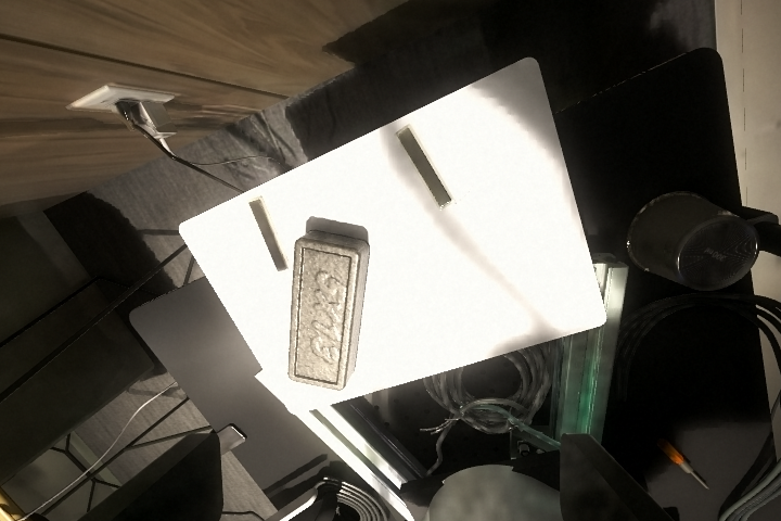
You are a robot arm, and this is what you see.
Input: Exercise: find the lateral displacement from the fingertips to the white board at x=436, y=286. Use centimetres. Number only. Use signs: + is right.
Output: +2.1
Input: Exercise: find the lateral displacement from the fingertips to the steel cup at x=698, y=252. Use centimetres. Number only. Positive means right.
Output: +20.6
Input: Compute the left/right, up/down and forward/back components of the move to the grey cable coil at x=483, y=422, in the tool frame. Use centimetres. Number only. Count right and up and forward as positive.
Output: (+7.4, -12.3, +27.8)
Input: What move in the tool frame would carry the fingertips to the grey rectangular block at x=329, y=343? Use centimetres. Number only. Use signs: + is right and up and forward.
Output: (-6.6, -1.9, +20.0)
